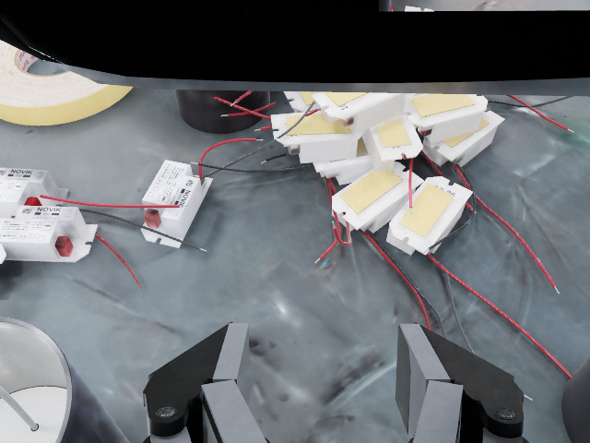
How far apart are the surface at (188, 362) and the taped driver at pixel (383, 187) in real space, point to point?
Approx. 39.6 cm
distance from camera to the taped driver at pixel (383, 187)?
Approx. 52.3 cm
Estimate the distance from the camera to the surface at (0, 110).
Approx. 61.2 cm
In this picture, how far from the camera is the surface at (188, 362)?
Approx. 14.9 cm
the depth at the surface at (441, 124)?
Approx. 54.0 cm
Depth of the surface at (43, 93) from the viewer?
Approx. 61.3 cm
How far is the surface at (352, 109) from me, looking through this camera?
Approx. 50.9 cm
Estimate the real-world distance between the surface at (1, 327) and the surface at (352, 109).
Approx. 33.7 cm
